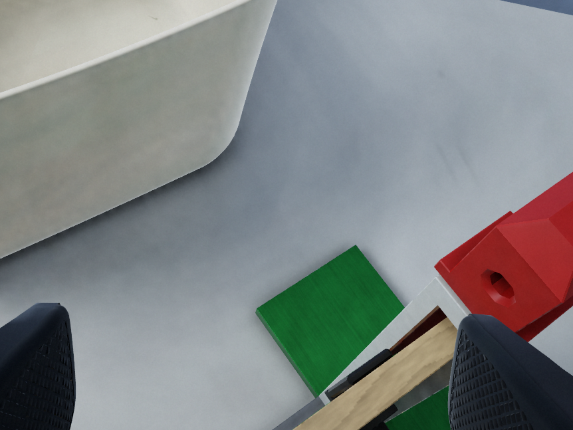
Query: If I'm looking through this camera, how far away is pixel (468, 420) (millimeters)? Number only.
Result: 115
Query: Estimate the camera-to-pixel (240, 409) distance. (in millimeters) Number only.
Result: 333
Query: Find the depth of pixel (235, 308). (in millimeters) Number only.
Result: 355
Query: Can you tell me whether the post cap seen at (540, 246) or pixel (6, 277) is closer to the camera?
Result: post cap seen at (540, 246)
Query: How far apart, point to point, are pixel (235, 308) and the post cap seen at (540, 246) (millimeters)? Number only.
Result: 220
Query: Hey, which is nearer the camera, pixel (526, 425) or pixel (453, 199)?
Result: pixel (526, 425)
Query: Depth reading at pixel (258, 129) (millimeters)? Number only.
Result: 403
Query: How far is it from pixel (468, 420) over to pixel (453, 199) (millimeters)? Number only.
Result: 298
